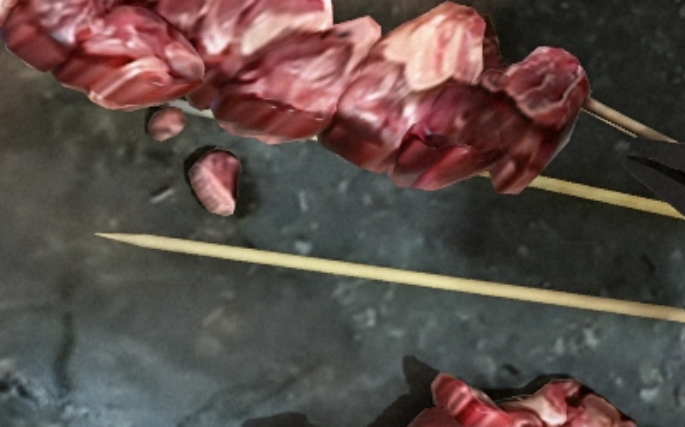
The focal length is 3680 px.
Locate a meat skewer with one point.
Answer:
(160, 31)

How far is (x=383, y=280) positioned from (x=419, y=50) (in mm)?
170

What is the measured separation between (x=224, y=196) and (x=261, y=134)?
0.449ft

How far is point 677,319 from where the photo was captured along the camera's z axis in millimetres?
1135

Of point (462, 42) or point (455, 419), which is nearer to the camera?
point (462, 42)

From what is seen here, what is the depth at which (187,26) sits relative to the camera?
3.305 feet

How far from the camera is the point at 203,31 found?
1.01 meters

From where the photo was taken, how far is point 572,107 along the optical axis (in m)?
0.99

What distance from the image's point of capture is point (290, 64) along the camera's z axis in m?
1.00

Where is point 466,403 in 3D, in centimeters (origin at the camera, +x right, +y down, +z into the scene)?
(3.7, 5.7, 110.1)

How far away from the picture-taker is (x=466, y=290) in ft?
3.75

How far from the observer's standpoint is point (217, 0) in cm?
100.4

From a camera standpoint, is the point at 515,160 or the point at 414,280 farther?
the point at 414,280

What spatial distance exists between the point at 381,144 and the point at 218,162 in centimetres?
16.2

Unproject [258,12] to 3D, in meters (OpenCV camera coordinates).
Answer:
(-0.023, -0.055, 1.005)

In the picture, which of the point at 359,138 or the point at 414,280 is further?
the point at 414,280

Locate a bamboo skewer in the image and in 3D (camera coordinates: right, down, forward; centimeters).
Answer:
(363, 273), at (0.6, 1.9, 114.5)

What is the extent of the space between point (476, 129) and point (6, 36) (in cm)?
13.1

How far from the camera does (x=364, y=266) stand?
3.757ft
